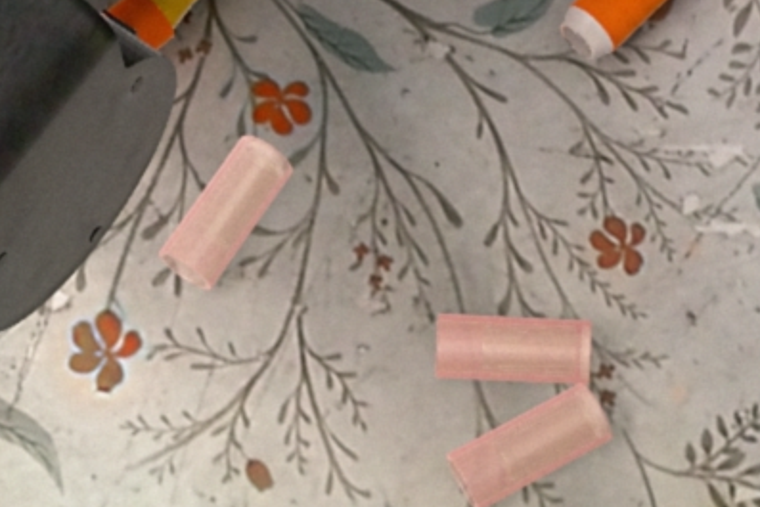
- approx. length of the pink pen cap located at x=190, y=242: 3.8 centimetres
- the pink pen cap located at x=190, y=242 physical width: 1.5 centimetres
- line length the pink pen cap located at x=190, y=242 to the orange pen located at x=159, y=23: 5.8 centimetres
